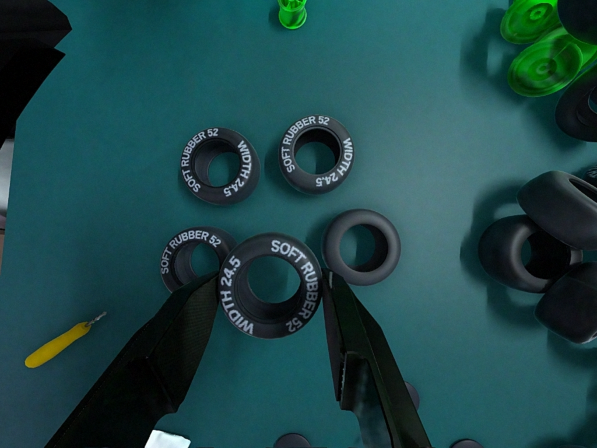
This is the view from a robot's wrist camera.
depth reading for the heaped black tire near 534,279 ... 0.118 m.
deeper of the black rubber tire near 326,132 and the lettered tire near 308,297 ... The black rubber tire.
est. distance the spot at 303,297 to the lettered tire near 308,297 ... 0.002 m.
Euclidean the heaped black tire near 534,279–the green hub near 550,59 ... 0.137 m.
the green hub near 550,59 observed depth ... 0.123 m.
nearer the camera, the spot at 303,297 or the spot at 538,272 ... The spot at 303,297.
